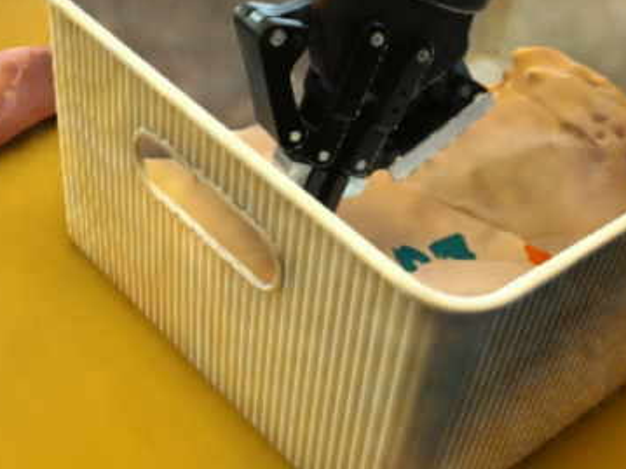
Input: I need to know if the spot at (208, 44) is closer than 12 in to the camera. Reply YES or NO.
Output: NO
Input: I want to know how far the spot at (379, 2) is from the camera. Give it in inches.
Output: 19 in
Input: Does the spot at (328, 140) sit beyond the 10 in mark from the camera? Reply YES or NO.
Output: YES
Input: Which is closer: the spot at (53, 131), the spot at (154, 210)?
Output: the spot at (154, 210)
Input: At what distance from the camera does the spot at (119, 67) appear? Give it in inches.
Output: 20 in
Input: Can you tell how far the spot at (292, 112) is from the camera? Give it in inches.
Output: 19 in
